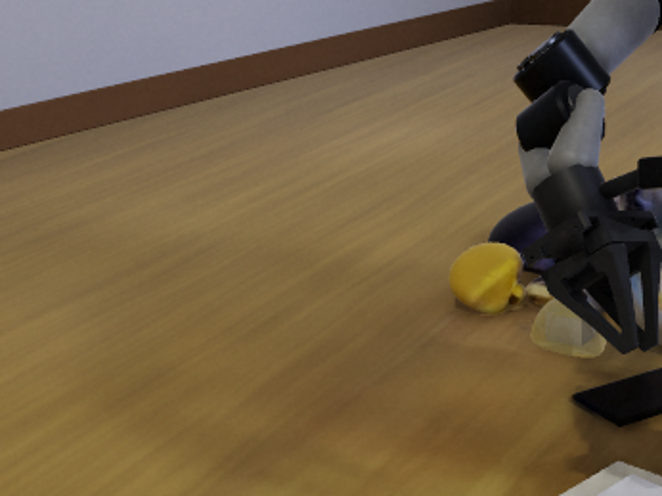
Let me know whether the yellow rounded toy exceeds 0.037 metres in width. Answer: Yes.
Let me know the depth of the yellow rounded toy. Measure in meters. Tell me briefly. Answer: The yellow rounded toy sits about 1.46 metres away.
